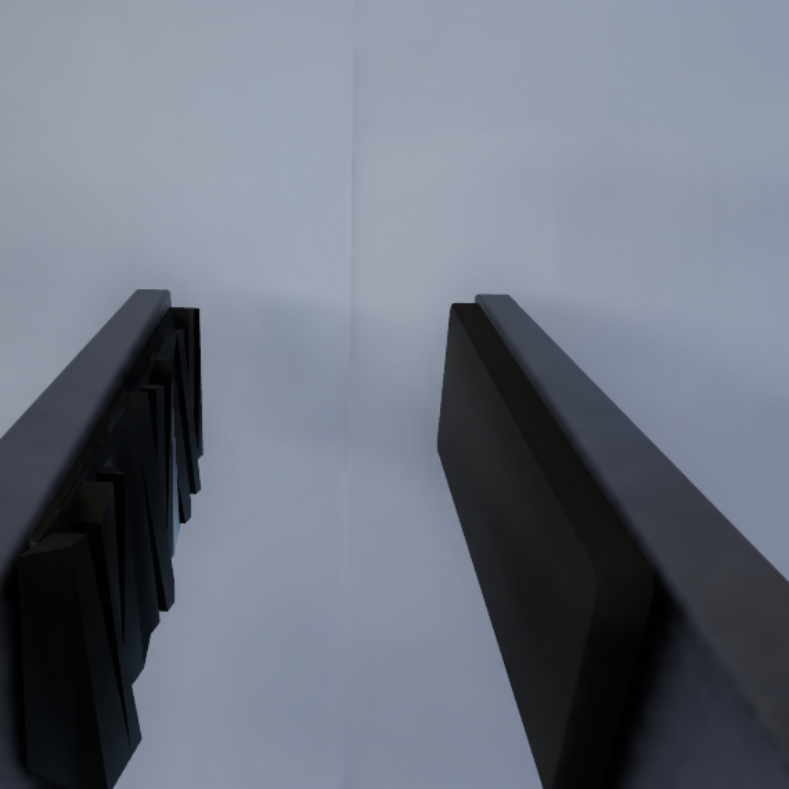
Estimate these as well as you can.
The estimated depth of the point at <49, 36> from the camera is 10.1 cm.
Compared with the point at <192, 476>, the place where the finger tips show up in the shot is higher.
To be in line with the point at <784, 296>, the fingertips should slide 6.8 cm right.
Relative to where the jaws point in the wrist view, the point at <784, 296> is 0.2 cm up.
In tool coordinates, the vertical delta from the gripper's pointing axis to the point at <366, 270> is 0.6 cm up.
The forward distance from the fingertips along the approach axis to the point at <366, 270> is 2.5 cm.
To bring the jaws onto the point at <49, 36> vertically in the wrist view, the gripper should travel 3.6 cm up.
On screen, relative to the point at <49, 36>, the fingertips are lower.
